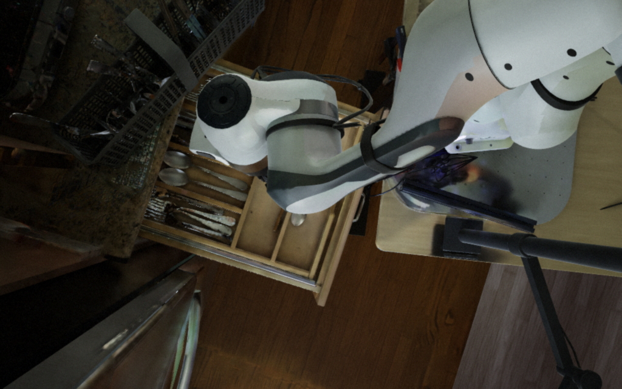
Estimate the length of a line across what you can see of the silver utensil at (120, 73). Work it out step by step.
Physical span ≈ 10.9 cm
Endpoints: (87, 65), (143, 79)
Span in the image = sqrt((143 - 87)^2 + (79 - 65)^2) = 58 px
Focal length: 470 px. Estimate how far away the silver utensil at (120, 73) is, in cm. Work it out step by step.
Distance from the camera = focal length * physical span / span in the image = 470 * 10.9 / 58 = 88.3 cm
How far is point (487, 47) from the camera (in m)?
0.400
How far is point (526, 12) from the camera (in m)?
0.375
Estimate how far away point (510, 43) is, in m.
0.390
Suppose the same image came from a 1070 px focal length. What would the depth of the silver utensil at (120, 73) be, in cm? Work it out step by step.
Distance from the camera = focal length * physical span / span in the image = 1070 * 10.9 / 58 = 201.1 cm
